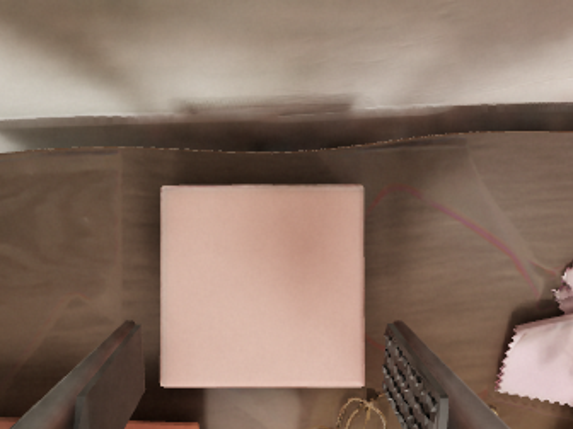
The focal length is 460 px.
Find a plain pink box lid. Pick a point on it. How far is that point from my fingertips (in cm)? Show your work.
Where the fingertips would meet: pixel (263, 356), depth ≈ 15.7 cm
Plain pink box lid: pixel (256, 264), depth ≈ 16.4 cm
Ahead = object depth - fingertip depth = 16.4 - 15.7 = 0.7 cm
Right of the fingertips ≈ -0.3 cm
Down from the fingertips ≈ -3.1 cm
Total distance = √(ahead² + right² + down²) = √(0.7² + (-0.3)² + (-3.1)²) = 3.2 cm
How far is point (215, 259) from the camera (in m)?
0.164
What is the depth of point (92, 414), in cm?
11.1
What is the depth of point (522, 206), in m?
0.195
